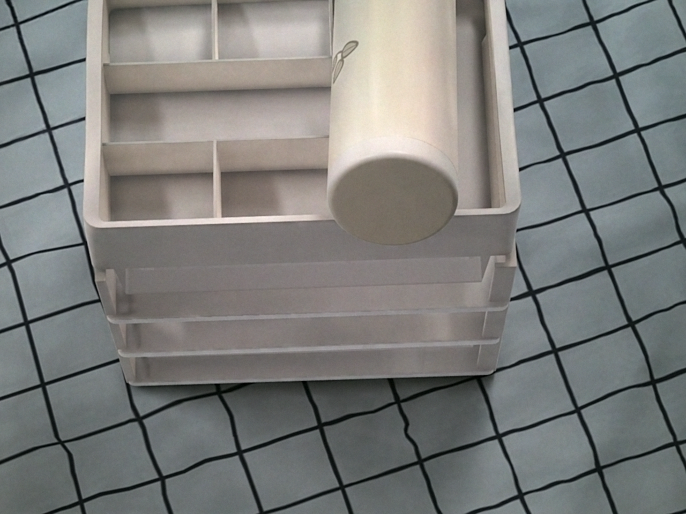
What's the depth of point (608, 433) in this frame? Reply in plain English.
The camera is 4.5 ft from point (608, 433).
Camera-wise, point (685, 25) or point (482, 4), which is closer? Reply in plain English.
Looks like point (482, 4).
What's the depth of the cream-white cylinder located at (396, 51) in this frame? Reply in plain English.
Maybe 3.7 ft.
How much distance separates the camera from point (401, 423)? Reply in plain English.
Looks like 4.5 ft.
